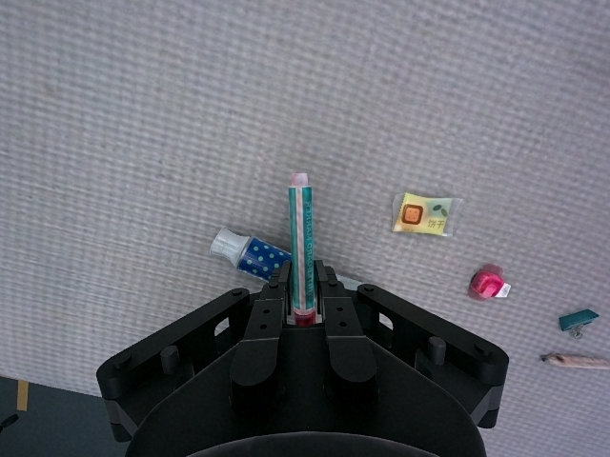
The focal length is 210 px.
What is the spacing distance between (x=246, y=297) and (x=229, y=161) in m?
0.16

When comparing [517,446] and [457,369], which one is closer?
[457,369]

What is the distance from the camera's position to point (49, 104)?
0.666 ft

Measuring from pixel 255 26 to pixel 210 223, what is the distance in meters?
0.19

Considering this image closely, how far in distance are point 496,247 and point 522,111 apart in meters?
0.14

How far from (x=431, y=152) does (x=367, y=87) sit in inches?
3.63

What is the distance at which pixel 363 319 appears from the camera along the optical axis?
4.12 inches

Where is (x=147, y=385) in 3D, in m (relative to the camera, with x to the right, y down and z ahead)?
(-0.050, 0.050, 0.066)

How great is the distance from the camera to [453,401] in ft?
0.17

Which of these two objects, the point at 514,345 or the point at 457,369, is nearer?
the point at 457,369

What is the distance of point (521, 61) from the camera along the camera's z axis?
197mm

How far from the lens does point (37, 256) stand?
0.24 metres

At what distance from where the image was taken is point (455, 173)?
0.22 metres

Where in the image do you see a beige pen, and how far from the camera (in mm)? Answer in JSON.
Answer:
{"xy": [558, 362], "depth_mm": 256}

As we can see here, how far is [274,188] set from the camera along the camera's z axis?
0.725 feet

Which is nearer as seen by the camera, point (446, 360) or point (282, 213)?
point (446, 360)

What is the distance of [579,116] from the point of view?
20.7cm

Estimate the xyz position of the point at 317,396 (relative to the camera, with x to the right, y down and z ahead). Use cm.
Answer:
(0.3, 4.4, 5.5)

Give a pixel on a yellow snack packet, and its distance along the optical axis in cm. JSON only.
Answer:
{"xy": [442, 208], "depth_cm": 21.7}
